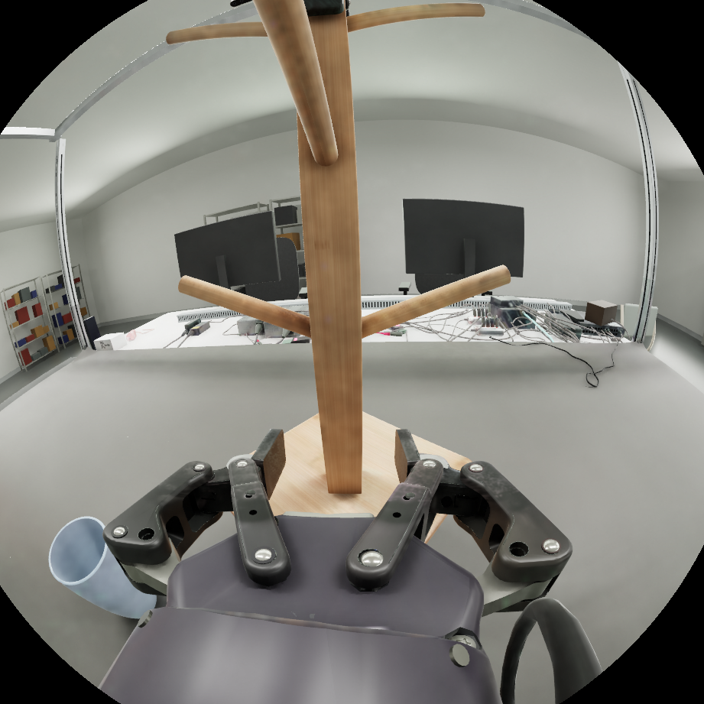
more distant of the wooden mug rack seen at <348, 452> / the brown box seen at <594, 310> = The brown box.
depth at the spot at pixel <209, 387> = 597 mm.
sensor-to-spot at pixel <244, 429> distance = 448 mm.
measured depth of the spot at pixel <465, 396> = 508 mm.
